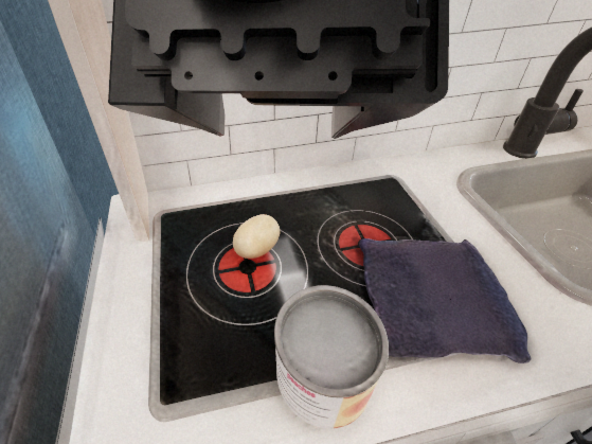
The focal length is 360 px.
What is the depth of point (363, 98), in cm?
10.8
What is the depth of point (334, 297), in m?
0.237
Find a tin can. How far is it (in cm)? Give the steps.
Pixel: (294, 396)
Opposite edges: (277, 380), (364, 409)
Apparent span = √((364 − 277)² + (409 − 380)²) = 92 px
Physical span ≈ 5.3 cm
Depth = focal length × physical span ÷ apparent span = 360 × 5.3 ÷ 92 = 20.7 cm
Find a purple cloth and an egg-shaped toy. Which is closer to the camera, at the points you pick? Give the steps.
Purple cloth: at (462, 311), depth ≈ 27.1 cm
Egg-shaped toy: at (259, 228), depth ≈ 30.8 cm
Comparison: 27.1 < 30.8
Answer: purple cloth
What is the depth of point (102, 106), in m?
0.257
